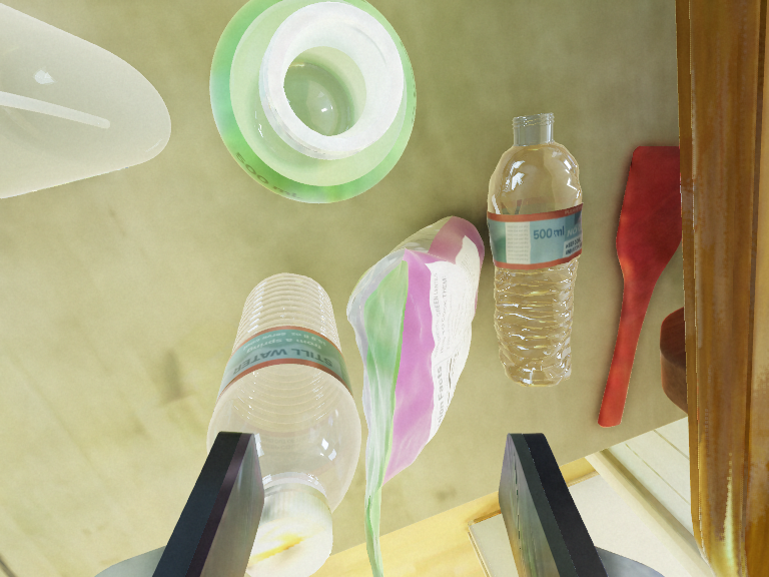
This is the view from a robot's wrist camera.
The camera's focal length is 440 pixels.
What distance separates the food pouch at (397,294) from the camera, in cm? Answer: 12.4 cm
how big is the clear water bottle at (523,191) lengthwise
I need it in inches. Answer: 7.2 in
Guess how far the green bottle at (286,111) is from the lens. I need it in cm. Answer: 8.5 cm
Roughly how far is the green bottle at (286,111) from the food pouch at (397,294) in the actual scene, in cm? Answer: 5.7 cm
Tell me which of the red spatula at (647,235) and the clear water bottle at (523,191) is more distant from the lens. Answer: the red spatula
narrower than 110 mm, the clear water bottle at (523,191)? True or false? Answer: true
